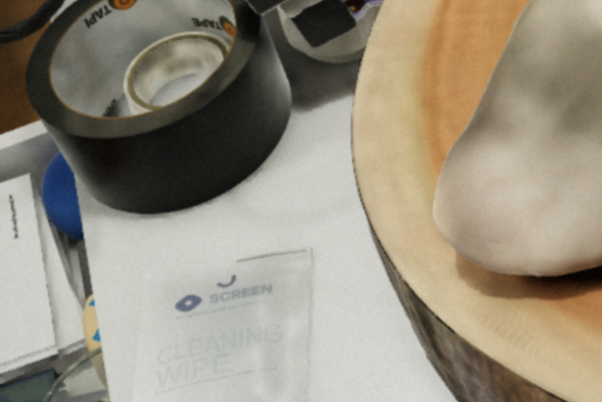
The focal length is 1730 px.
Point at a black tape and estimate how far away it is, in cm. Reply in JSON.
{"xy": [119, 172], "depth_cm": 68.1}
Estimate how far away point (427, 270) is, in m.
0.57
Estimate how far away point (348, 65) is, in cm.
74.0
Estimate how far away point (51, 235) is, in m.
1.01
